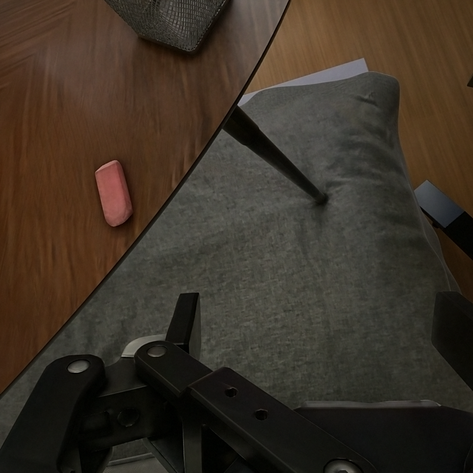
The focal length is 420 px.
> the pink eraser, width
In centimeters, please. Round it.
2cm
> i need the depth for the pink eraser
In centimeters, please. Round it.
33cm
